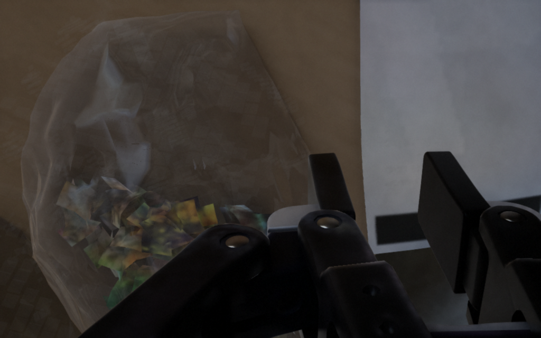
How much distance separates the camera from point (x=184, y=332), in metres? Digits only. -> 0.099
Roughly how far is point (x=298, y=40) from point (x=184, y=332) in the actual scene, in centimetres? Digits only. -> 19.8
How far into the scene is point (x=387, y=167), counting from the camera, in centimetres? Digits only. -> 30.2
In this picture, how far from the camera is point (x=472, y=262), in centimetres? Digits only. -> 13.4
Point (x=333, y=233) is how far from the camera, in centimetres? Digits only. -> 12.2
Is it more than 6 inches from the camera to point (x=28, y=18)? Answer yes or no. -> yes
